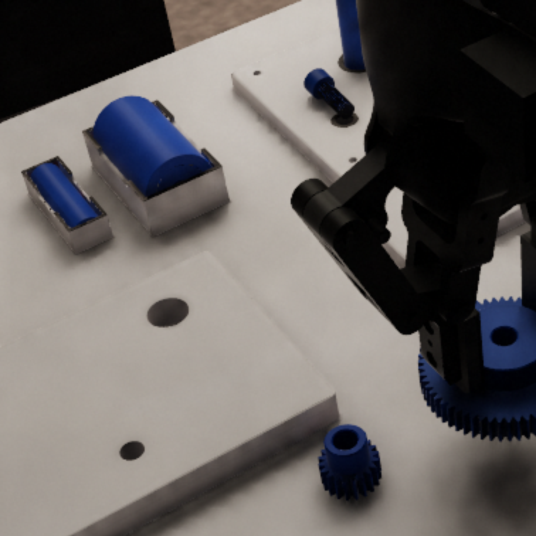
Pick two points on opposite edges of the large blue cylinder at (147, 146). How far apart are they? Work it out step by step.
True size ≈ 3.2 cm
Opposite edges: (121, 172), (172, 123)
Apparent size = √((172 - 121)² + (172 - 123)²) = 71 px
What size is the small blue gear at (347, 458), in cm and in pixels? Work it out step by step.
True size ≈ 2.8 cm
Opposite edges: (341, 425), (356, 500)
Apparent size = √((356 - 341)² + (500 - 425)²) = 76 px
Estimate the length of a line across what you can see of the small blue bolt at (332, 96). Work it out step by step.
True size ≈ 3.0 cm
Opposite edges: (309, 73), (351, 116)
Apparent size = √((351 - 309)² + (116 - 73)²) = 60 px
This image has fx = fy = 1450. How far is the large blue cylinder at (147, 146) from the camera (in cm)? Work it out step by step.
Depth = focal length · true size / apparent size = 1450 · 3.2 / 71 = 65.4 cm
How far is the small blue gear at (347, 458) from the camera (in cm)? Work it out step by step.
Depth = focal length · true size / apparent size = 1450 · 2.8 / 76 = 53.4 cm
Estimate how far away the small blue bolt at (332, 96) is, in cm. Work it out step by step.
Depth = focal length · true size / apparent size = 1450 · 3.0 / 60 = 72.5 cm
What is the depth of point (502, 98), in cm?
33.7
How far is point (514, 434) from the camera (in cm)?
50.0
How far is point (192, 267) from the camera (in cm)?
60.2
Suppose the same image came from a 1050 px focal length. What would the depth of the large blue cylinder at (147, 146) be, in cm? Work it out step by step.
Depth = focal length · true size / apparent size = 1050 · 3.2 / 71 = 47.3 cm
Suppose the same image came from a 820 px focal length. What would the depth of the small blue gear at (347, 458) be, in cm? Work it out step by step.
Depth = focal length · true size / apparent size = 820 · 2.8 / 76 = 30.2 cm
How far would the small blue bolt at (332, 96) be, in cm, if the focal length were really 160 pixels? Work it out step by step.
Depth = focal length · true size / apparent size = 160 · 3.0 / 60 = 8.0 cm
